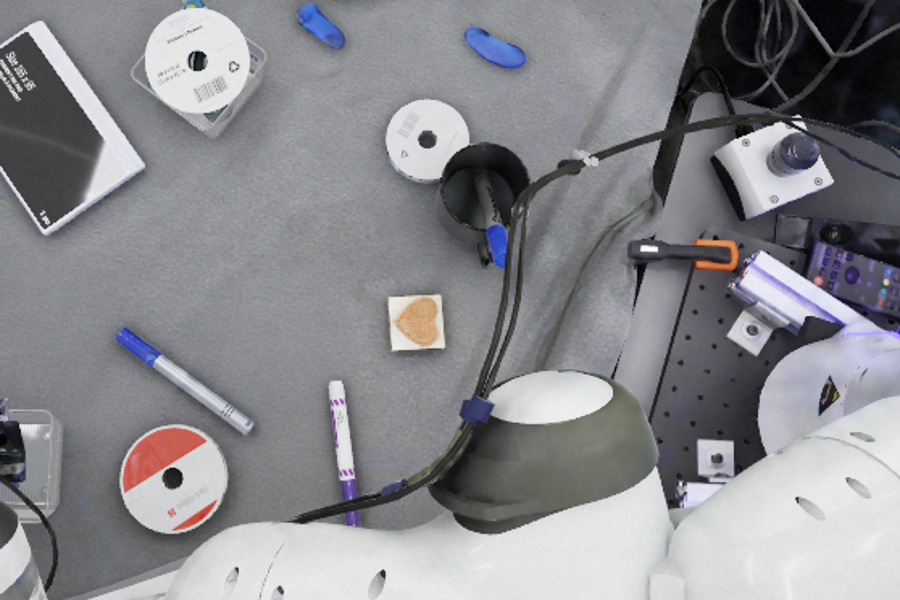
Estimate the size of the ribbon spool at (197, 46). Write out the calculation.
Real size ≈ 9.9 cm
Edges: (197, 8), (197, 112)
Size in pixels = 112 - 8 = 104 px
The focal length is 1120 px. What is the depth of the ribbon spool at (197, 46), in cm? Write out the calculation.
Distance = focal length × real size / size in pixels = 1120 × 9.9 / 104 = 106.6 cm
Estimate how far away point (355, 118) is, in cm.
114.6
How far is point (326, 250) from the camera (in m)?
1.120
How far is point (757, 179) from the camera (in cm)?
106.3
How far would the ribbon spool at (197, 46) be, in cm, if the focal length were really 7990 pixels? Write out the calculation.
Distance = focal length × real size / size in pixels = 7990 × 9.9 / 104 = 760.6 cm
